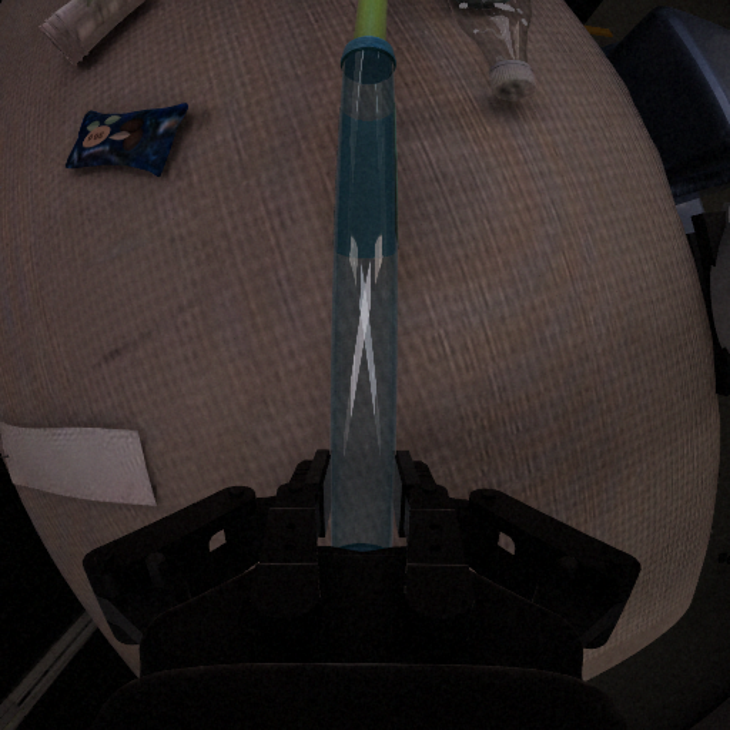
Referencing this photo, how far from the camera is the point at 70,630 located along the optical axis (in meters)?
0.476

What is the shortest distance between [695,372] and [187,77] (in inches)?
19.69

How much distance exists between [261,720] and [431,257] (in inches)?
9.19

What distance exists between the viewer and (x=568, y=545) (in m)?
0.073

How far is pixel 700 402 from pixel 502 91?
314 mm

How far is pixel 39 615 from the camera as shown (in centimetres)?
41.8

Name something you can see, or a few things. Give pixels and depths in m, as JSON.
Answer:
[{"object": "blue snack packet", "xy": [96, 136], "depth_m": 0.193}, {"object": "white paper strip", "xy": [74, 468], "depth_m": 0.238}]

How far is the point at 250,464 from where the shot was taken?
240 millimetres

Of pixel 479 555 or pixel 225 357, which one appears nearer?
pixel 479 555

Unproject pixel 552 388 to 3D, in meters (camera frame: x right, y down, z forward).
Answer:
(0.132, 0.017, 0.234)

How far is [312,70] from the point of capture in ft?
0.678

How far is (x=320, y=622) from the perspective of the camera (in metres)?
0.052

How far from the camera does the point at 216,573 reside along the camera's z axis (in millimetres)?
89

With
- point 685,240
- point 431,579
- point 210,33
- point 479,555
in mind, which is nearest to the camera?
point 431,579

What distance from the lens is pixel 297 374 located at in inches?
9.17

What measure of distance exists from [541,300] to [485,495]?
0.565 ft

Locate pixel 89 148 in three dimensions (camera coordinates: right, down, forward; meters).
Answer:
(-0.219, -0.171, 0.195)

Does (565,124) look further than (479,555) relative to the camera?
Yes
